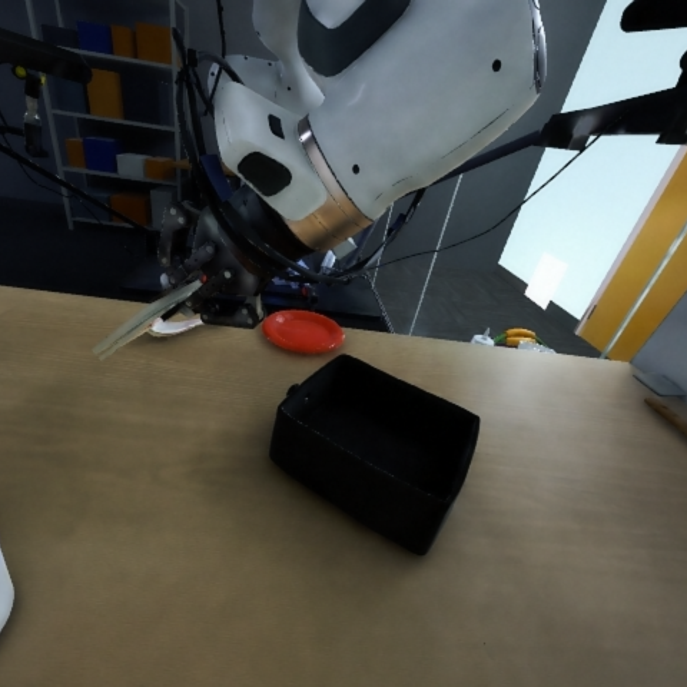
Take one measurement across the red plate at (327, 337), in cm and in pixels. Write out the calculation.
Physical size ≈ 13.1 cm
Opposite edges: (263, 332), (343, 332)
Size in the image = 343 - 263 = 80 px
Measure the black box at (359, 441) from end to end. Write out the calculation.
Physical size ≈ 16.8 cm
Opposite edges: (281, 402), (460, 491)
Size in the image = √((460 - 281)² + (491 - 402)²) = 200 px
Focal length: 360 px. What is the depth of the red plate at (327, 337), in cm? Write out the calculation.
Distance from the camera = focal length · physical size / size in the image = 360 · 13.1 / 80 = 59.0 cm
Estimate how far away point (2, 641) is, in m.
0.219
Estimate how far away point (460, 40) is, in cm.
18.9
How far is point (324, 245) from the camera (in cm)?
27.5
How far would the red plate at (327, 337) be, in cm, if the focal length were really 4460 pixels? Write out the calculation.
Distance from the camera = focal length · physical size / size in the image = 4460 · 13.1 / 80 = 730.3 cm
